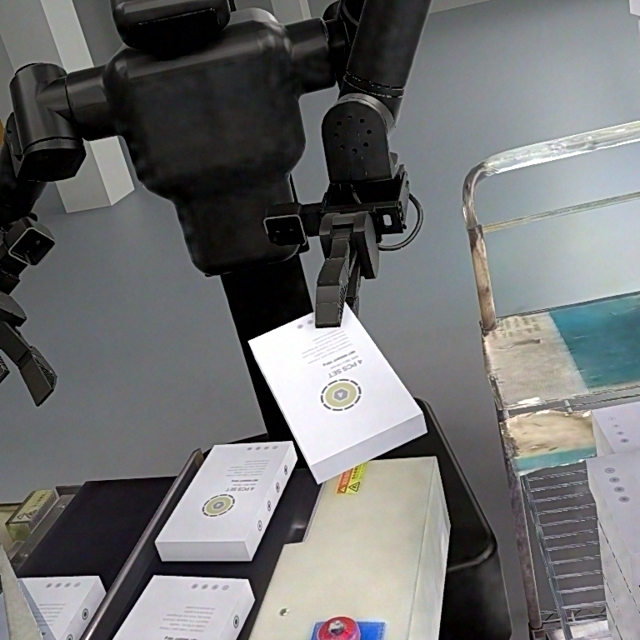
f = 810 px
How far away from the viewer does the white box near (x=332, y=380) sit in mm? 792
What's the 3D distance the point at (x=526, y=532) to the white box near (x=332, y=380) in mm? 798
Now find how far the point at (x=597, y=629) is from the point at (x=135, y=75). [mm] 1225
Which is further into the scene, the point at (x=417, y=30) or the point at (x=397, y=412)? point at (x=417, y=30)
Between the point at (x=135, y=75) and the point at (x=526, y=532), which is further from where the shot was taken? point at (x=526, y=532)
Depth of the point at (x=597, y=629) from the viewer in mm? 1465
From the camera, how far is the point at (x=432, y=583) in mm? 881
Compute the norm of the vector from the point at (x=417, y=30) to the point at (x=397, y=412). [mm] 445
